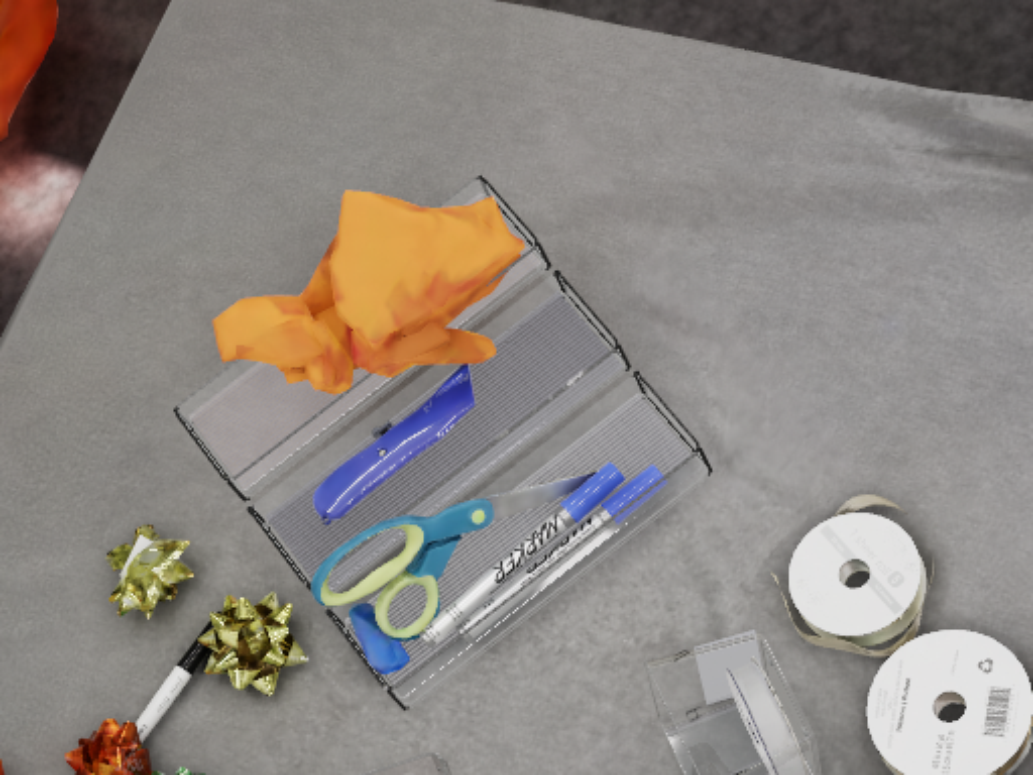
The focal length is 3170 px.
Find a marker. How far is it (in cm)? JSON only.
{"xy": [531, 547], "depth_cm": 203.0}
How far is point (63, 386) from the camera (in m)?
2.208
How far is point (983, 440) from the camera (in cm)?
200.3
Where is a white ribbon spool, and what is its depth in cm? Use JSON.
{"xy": [820, 594], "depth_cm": 196.5}
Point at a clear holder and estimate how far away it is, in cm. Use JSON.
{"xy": [729, 685], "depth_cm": 187.9}
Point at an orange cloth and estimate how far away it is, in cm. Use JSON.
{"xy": [450, 253], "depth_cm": 202.2}
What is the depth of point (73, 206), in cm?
227.4
